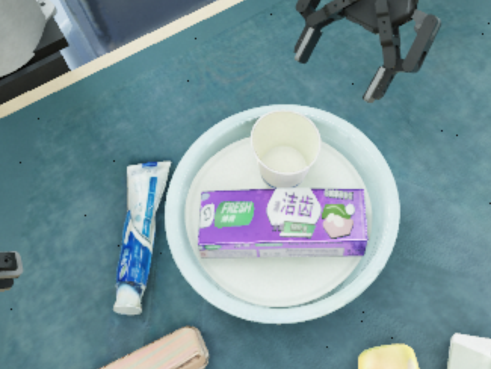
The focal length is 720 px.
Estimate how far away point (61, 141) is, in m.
0.943
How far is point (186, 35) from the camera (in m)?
1.021
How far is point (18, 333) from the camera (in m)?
0.818
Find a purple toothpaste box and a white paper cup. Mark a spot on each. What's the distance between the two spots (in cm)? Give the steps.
Purple toothpaste box: pixel (287, 232), depth ≈ 74.6 cm
White paper cup: pixel (298, 148), depth ≈ 82.9 cm
Difference across the image ≈ 8.2 cm
Depth difference = 82.9 − 74.6 = 8.3 cm
Total distance = √(difference across the image² + depth difference²) = √(8.2² + 8.3²) = 11.7 cm
